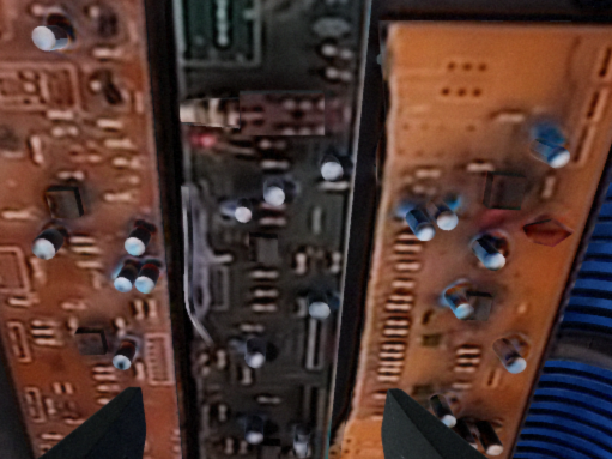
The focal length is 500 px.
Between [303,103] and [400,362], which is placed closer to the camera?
[303,103]

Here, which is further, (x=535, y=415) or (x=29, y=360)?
(x=535, y=415)

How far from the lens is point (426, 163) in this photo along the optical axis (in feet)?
0.45

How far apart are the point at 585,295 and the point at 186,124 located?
13.2 centimetres

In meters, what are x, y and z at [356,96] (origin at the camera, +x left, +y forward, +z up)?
(-0.012, 0.128, 0.033)

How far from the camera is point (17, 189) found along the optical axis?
0.13 meters

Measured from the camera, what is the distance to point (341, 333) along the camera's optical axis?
6.38 inches

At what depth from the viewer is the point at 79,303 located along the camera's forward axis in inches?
5.77

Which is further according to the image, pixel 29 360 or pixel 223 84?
pixel 29 360

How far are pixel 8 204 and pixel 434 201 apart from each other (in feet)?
0.39

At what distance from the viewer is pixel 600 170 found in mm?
143

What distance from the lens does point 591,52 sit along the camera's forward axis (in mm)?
130

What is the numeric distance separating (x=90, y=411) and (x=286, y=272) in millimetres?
86

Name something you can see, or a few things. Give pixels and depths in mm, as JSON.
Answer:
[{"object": "yellow-orange circuit board", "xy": [467, 215], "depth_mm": 145}, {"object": "long dark circuit board", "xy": [240, 259], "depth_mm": 143}]

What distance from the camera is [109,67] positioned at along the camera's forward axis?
12.2cm

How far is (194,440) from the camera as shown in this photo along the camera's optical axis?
0.556 ft

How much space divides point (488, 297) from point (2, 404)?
0.17 metres

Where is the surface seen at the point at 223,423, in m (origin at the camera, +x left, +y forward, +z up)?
(0.029, 0.167, -0.067)
